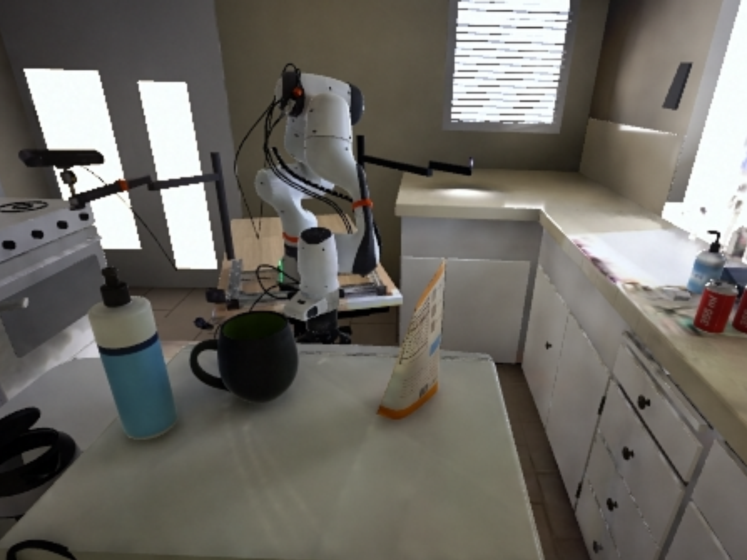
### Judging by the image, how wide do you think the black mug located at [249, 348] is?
5.4 inches

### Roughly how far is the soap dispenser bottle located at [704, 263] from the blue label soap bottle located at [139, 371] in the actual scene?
53.1 inches

